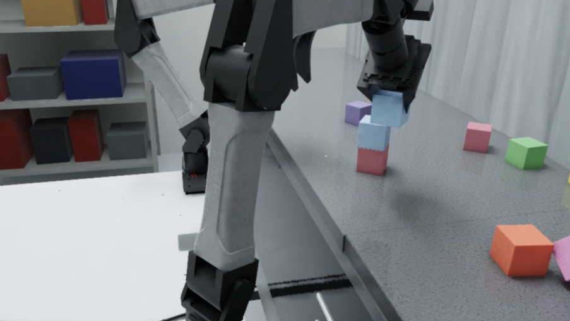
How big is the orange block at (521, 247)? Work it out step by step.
True size ≈ 7.5 cm
Endpoints: (521, 224), (522, 275)
Size in the image = √((522 - 521)² + (275 - 224)²) = 51 px
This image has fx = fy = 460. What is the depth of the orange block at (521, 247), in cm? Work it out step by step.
Depth = focal length · true size / size in the image = 460 · 7.5 / 51 = 67.6 cm
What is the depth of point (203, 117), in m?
1.11
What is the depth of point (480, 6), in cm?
125.8
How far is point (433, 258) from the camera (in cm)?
69.9
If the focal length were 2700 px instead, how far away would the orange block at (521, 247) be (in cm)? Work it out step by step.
Depth = focal length · true size / size in the image = 2700 · 7.5 / 51 = 397.1 cm
